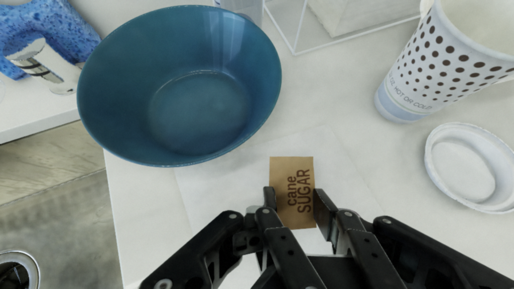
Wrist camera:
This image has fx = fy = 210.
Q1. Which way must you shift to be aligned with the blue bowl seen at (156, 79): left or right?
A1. Left.

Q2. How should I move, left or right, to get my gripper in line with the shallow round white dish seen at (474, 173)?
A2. Right.

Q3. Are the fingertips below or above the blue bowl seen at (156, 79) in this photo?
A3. Below.

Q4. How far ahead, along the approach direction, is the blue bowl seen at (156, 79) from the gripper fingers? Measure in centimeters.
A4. 10.1 cm.

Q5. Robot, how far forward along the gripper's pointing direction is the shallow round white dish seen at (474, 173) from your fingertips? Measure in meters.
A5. 0.050 m.

